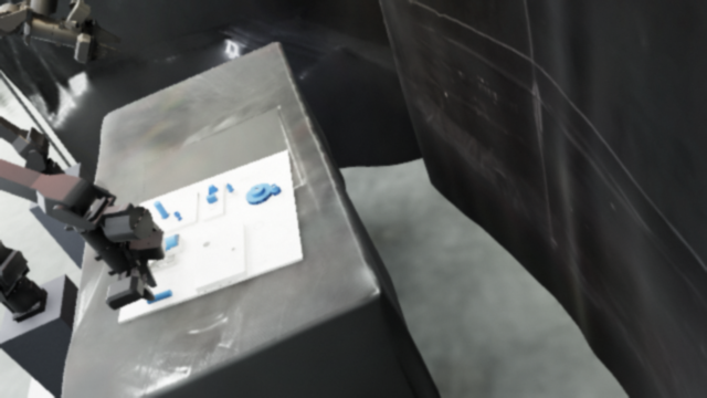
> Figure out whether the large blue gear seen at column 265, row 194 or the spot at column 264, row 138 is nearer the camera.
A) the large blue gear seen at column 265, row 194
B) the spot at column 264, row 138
A)
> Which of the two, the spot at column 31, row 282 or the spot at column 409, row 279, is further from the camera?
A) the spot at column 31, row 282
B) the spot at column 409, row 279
B)
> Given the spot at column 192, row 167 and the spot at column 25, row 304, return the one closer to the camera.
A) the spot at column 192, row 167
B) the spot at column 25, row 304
B)
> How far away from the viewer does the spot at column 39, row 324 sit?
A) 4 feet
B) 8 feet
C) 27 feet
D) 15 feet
A)
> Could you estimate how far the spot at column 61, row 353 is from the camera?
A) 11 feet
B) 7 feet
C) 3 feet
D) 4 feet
D)
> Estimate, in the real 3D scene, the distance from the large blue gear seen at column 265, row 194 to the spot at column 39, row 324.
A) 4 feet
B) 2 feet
B)
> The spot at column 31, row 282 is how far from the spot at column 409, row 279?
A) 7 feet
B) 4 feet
B)
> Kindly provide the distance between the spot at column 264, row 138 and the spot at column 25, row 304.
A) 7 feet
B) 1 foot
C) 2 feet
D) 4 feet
C)
